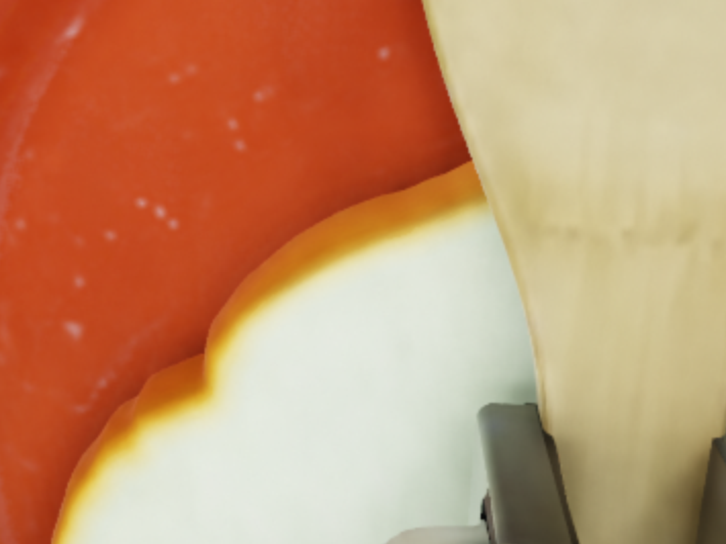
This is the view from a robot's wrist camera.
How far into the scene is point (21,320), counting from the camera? About 0.194m from the camera.
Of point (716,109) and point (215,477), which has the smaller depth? Pretty sure it's point (716,109).
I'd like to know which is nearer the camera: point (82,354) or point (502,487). Point (502,487) is nearer the lens.
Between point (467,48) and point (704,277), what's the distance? Close to 0.035m.
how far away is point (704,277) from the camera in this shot Maybe 0.158m.
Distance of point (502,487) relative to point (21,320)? They're about 0.075m apart.
